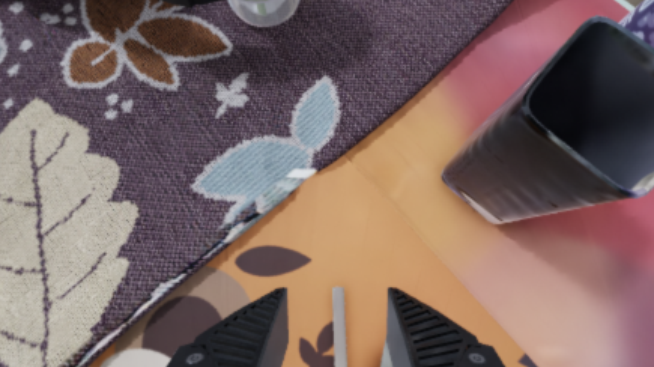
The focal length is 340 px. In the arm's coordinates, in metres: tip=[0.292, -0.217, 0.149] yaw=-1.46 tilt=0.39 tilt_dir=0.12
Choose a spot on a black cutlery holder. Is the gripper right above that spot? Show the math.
Black cutlery holder: pixel (611, 103)
Where the gripper would land: (339, 296)
Gap right in the image ≈ 0.149 m
Gap up in the image ≈ 0.107 m
Image right, in the arm's axes = (cos(yaw), sin(yaw)) = (cos(-1.46), sin(-1.46)) = (0.111, -0.994)
Image up, in the arm's axes = (-sin(yaw), cos(yaw)) = (0.994, 0.111)
Move = gap right * image right + gap up * image up = 0.149 * (0.111, -0.994) + 0.107 * (0.994, 0.111) = (0.123, -0.136) m
Target = tip + move = (0.292, -0.217) + (0.123, -0.136) = (0.415, -0.353) m
Length of the move = sqrt(0.123^2 + (-0.136)^2) = 0.183 m
Lined up (within 0.02 m)? 0.183 >= 0.02, so no
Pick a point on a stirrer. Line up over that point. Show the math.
Stirrer: pixel (342, 366)
Where the gripper would land: (339, 296)
Gap right in the image ≈ 0.002 m
Gap up in the image ≈ -0.045 m
Image right, in the arm's axes = (cos(yaw), sin(yaw)) = (cos(-1.46), sin(-1.46)) = (0.111, -0.994)
Image up, in the arm's axes = (-sin(yaw), cos(yaw)) = (0.994, 0.111)
Move = gap right * image right + gap up * image up = 0.002 * (0.111, -0.994) + (-0.045) * (0.994, 0.111) = (-0.045, -0.007) m
Target = tip + move = (0.292, -0.217) + (-0.045, -0.007) = (0.247, -0.224) m
Length of the move = sqrt((-0.045)^2 + (-0.007)^2) = 0.046 m
Lined up to begin with (within 0.02 m)? 0.046 >= 0.02, so no
